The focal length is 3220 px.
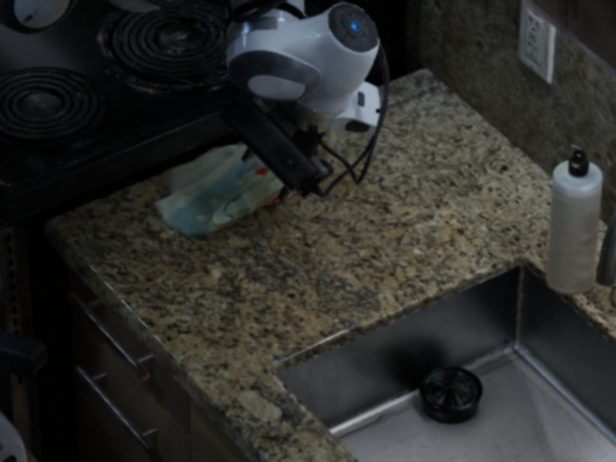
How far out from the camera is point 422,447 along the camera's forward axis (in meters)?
4.097

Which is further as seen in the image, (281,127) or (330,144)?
(330,144)

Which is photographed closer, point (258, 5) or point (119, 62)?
point (258, 5)

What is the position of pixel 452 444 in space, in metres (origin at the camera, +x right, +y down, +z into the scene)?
(0.184, 0.272, 4.102)

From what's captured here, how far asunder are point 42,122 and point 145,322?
36.7cm

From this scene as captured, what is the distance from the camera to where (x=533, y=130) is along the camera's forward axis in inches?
167.72

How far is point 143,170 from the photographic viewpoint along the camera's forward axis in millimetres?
4256

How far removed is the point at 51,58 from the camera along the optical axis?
4.382 metres

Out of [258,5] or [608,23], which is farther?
[258,5]

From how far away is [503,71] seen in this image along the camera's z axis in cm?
427.0

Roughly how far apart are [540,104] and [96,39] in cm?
63.2

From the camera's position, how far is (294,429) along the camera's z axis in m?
3.892

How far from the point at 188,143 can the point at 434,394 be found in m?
0.479

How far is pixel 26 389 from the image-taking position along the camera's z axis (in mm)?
4363

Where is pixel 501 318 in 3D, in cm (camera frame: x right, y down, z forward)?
(25.1, 11.4, 419.2)

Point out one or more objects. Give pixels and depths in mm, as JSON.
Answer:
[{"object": "white soap bottle", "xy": [573, 227], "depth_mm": 4007}, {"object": "black sink stopper", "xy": [465, 397], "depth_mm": 4129}, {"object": "cupboard drawer", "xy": [117, 415], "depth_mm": 4220}, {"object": "stove coil", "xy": [46, 111], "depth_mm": 4275}]

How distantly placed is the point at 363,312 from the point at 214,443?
0.249m

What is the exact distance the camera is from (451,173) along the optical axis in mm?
4268
